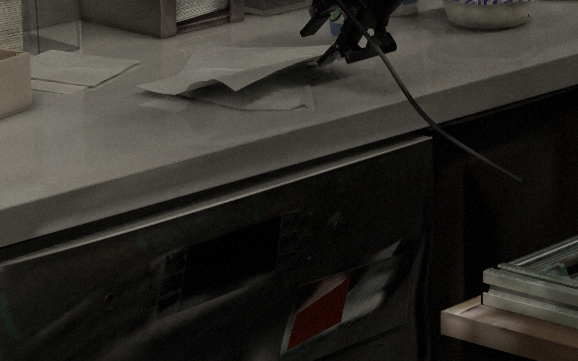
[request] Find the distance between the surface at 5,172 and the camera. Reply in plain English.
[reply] In camera coordinates, the surface at 5,172 has a depth of 2.54 metres.
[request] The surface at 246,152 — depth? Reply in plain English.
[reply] As far as I can tell, the surface at 246,152 is 2.64 metres from the camera.
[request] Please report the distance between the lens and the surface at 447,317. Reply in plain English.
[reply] The z-distance from the camera to the surface at 447,317 is 2.47 metres.
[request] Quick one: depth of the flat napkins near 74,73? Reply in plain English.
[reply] Measured from the camera, the flat napkins near 74,73 are 2.90 metres away.
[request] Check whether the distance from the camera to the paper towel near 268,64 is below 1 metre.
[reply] no
